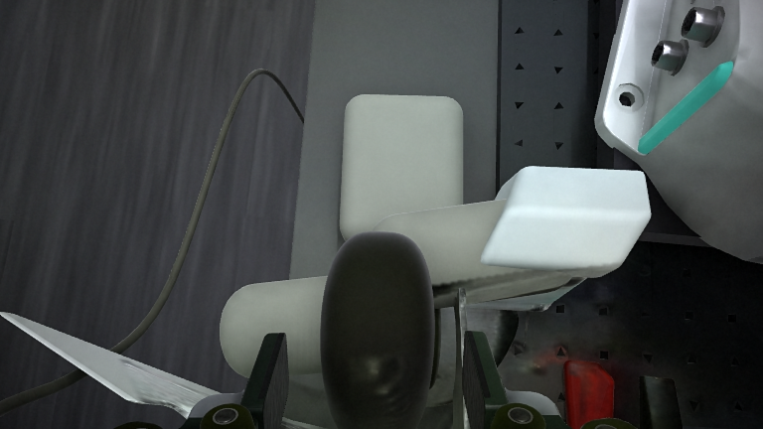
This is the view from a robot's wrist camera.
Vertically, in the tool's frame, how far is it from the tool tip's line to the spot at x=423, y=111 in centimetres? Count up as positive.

5.0

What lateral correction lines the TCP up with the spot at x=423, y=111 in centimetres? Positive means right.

2.6

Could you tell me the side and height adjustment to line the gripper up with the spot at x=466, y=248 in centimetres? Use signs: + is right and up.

[3.7, 1.1]

